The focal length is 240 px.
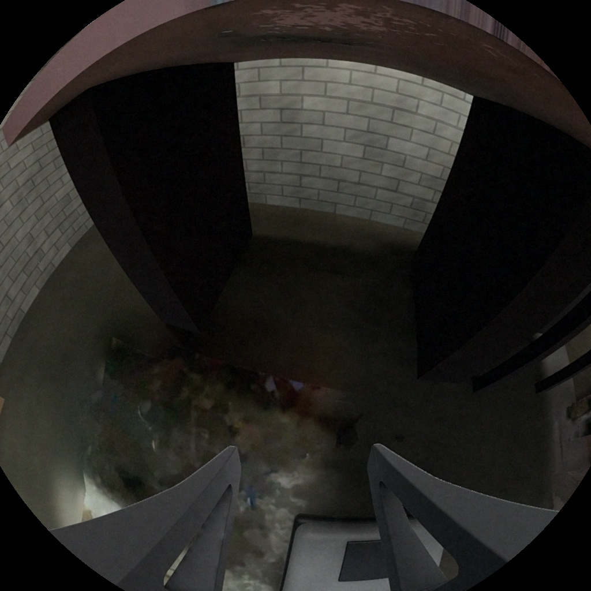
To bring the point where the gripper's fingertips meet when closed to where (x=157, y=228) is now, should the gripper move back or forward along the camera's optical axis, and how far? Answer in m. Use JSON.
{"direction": "forward", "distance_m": 0.495}

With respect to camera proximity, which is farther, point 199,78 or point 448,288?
point 448,288

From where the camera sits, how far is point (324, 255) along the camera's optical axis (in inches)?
49.43

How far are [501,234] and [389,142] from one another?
2.907 feet

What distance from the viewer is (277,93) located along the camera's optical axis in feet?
3.046

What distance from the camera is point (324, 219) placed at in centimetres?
146.1

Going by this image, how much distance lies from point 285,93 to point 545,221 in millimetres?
1263

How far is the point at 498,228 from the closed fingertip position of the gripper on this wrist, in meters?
0.719

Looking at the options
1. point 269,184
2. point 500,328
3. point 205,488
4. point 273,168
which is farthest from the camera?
point 269,184

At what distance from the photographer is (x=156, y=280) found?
688 millimetres

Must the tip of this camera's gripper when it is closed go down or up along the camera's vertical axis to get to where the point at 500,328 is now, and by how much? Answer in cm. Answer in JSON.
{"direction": "down", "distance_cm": 2.8}

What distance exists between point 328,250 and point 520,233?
990mm

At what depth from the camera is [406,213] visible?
134.7 centimetres

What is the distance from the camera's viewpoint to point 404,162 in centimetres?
108.7

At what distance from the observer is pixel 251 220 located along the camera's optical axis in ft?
4.738

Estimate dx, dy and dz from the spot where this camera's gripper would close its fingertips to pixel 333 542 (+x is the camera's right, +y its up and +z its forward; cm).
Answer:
(9.7, -58.5, 29.1)

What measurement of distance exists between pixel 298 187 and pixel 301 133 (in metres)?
0.374

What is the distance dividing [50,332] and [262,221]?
1.618 meters

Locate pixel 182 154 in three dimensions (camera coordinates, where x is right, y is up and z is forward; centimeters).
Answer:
(-34.5, 42.9, 57.2)

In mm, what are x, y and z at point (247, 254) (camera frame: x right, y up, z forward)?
(-261, 226, 1256)

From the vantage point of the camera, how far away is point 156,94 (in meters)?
0.367

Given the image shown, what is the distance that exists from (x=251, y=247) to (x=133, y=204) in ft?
2.790

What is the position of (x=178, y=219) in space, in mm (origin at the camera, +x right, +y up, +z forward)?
(-371, 242, 653)

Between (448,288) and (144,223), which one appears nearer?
(144,223)

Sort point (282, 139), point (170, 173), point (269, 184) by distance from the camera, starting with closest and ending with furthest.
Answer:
point (170, 173) → point (282, 139) → point (269, 184)

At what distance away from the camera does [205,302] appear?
95.7cm

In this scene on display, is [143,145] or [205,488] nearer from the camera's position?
[205,488]
